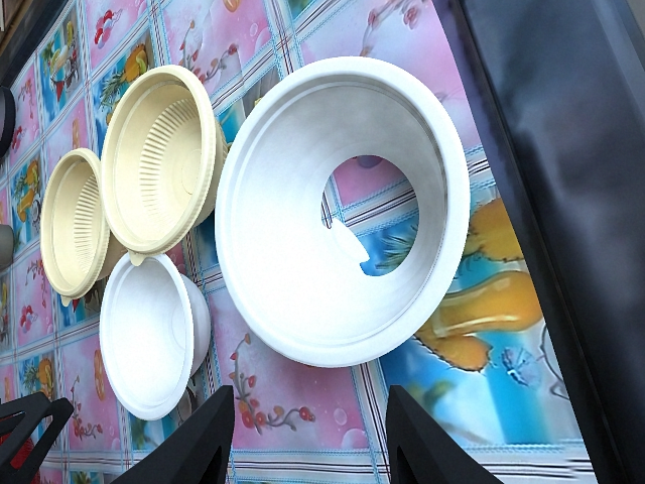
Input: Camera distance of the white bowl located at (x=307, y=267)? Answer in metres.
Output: Its depth is about 0.255 metres.
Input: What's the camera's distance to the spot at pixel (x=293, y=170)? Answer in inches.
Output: The depth is 10.0 inches.
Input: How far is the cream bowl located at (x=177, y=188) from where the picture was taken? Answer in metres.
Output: That's 0.358 metres.
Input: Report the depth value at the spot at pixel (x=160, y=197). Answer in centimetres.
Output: I'd estimate 36.3 centimetres.
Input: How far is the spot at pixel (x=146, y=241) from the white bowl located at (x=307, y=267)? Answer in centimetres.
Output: Roughly 14.7 centimetres.
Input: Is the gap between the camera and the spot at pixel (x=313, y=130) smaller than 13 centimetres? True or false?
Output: false
